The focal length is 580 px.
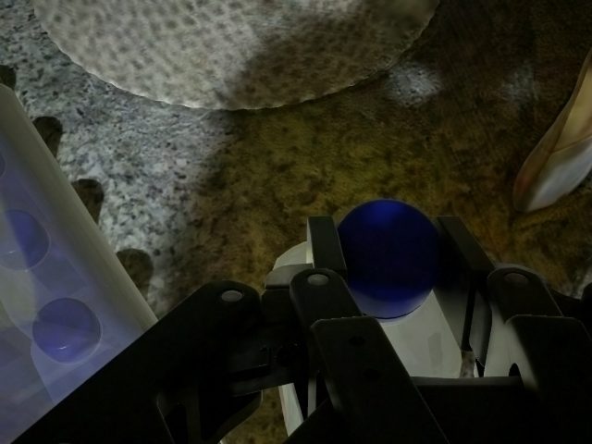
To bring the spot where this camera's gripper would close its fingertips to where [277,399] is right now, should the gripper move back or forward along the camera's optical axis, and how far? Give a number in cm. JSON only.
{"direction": "forward", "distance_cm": 17.1}

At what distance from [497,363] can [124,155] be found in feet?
1.18

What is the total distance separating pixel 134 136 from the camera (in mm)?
433

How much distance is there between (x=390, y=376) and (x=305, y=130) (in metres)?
0.36

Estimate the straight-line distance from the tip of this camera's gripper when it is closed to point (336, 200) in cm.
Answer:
24.0

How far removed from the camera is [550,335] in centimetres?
9.8

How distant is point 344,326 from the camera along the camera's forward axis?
0.10m

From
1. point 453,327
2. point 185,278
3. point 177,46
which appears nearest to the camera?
point 453,327

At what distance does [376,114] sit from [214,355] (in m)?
0.36

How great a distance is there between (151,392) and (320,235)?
72mm

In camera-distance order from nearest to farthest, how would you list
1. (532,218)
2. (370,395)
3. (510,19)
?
(370,395) → (532,218) → (510,19)

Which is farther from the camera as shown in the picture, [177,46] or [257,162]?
[177,46]

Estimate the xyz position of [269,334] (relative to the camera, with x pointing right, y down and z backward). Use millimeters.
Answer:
(-5, 23, -118)

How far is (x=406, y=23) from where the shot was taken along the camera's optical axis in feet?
1.61

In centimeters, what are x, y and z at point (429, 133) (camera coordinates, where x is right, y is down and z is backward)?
(10.1, -6.7, -44.1)

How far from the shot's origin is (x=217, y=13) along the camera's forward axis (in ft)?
1.61

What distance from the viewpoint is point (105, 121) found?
17.30 inches

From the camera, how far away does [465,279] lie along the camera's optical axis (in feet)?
0.45

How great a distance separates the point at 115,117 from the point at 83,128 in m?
0.02

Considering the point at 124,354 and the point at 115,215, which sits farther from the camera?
the point at 115,215

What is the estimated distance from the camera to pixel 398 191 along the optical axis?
1.360ft

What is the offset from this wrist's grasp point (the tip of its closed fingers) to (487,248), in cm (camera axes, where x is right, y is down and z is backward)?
(10.6, 1.1, -22.3)

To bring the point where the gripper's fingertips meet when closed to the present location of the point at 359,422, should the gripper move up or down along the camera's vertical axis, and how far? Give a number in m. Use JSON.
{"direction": "down", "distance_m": 0.020}

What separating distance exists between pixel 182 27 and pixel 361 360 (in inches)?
17.55

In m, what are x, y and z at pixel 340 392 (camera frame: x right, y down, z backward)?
(0.006, 0.025, -0.084)

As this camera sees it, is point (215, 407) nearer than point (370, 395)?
No

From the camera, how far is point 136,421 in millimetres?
83
